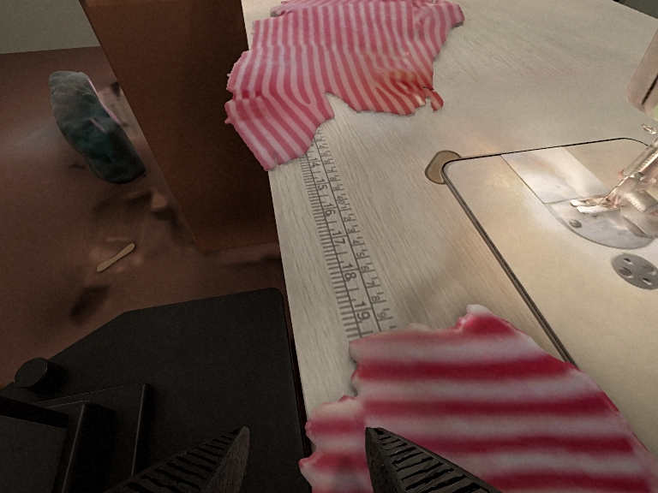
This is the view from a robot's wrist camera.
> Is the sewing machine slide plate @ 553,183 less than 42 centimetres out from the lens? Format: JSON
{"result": true}
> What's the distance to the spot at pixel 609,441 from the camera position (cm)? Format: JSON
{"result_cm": 13.2}
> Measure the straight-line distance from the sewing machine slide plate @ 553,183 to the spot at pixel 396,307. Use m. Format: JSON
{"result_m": 0.162}
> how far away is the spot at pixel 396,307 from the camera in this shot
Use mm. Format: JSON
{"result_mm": 169}
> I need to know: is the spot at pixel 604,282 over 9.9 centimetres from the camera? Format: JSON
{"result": true}
